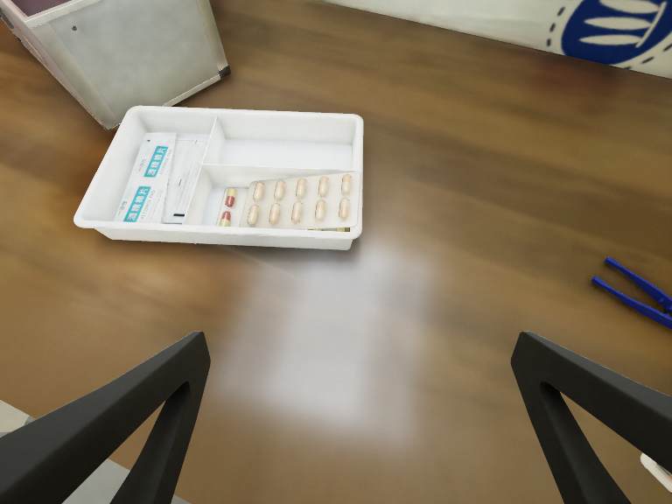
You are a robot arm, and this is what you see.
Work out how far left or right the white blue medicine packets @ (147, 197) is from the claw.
7.3 inches left

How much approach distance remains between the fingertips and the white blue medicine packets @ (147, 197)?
around 8.4 inches

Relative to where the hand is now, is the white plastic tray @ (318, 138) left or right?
left

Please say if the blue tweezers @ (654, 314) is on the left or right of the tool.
right

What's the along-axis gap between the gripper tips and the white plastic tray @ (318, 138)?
around 11.3 inches

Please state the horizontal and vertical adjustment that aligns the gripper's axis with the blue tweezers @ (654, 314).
9.8 inches right, 3.6 inches down

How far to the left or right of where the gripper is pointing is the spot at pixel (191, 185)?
5.9 inches left

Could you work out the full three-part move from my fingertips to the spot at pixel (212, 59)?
6.0 inches left, 3.7 inches up, 14.2 inches forward

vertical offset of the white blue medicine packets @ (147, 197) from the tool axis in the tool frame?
0.9 inches down

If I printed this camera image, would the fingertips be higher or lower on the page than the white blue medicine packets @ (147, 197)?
lower

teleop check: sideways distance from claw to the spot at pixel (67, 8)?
8.9 inches left

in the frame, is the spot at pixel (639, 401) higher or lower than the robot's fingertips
lower

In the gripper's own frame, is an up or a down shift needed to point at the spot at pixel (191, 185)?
down

